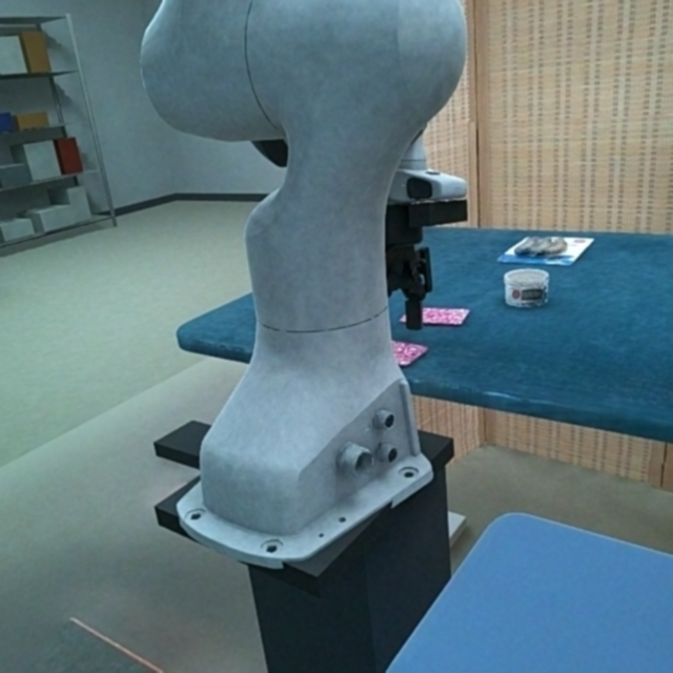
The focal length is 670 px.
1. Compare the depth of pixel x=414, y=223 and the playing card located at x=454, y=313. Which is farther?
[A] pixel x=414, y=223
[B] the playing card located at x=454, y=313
B
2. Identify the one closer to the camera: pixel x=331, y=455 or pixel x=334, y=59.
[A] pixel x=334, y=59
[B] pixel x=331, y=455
A
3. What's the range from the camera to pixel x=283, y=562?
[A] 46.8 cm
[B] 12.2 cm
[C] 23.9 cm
A
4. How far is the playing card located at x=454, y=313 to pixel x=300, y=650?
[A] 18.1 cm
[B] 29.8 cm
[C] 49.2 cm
C
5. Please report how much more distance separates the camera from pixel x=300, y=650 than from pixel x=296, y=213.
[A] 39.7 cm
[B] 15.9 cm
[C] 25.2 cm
B
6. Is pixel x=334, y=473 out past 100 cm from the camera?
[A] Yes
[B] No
B
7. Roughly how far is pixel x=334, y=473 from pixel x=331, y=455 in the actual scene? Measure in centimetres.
1.6 cm
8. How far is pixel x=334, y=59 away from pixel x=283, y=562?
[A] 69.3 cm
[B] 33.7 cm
B
